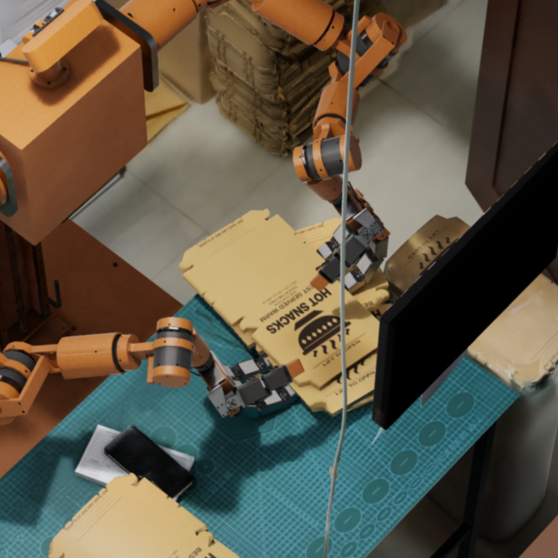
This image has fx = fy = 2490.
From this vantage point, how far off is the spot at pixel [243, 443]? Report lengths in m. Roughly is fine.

4.6

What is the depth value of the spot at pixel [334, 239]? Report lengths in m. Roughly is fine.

4.7

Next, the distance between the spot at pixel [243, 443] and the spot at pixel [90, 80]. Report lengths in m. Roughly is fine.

0.8

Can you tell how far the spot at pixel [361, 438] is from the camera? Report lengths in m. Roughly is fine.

4.6

